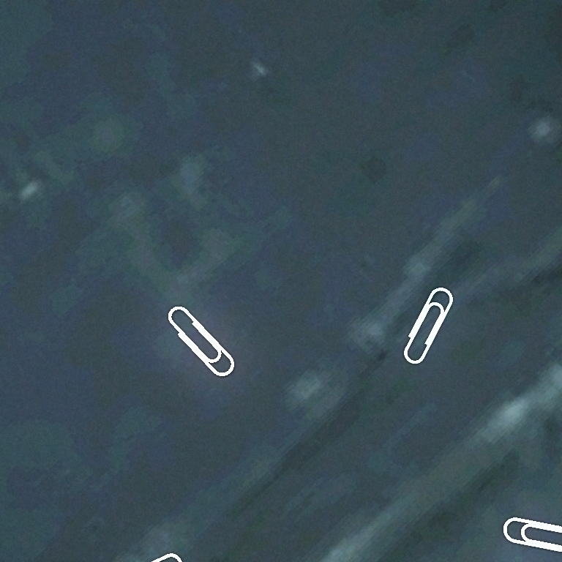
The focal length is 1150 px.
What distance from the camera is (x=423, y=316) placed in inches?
14.77

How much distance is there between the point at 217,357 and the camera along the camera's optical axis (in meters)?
0.366

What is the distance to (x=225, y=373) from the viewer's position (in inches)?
14.35

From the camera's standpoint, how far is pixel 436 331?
1.227 feet

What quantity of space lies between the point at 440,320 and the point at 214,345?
0.242ft

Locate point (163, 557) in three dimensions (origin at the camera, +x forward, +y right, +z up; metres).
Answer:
(0.345, -0.035, -0.083)

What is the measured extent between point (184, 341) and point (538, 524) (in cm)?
12.4

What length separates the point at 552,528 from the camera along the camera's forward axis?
1.171 feet

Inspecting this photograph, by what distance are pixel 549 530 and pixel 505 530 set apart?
0.046ft

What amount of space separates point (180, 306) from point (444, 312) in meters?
0.086

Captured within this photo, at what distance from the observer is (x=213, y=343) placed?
36.7 centimetres

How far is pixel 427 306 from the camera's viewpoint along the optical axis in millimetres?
376

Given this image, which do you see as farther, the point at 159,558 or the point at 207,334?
the point at 207,334

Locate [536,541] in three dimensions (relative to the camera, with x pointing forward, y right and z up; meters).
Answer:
(0.355, 0.079, -0.081)

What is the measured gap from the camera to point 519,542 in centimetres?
35.5

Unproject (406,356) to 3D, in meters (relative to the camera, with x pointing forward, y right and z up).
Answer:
(0.371, 0.040, -0.024)

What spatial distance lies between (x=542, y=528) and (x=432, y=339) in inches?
2.68

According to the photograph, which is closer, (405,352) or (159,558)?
(159,558)

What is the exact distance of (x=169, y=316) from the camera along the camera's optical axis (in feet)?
1.211

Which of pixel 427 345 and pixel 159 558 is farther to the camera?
pixel 427 345
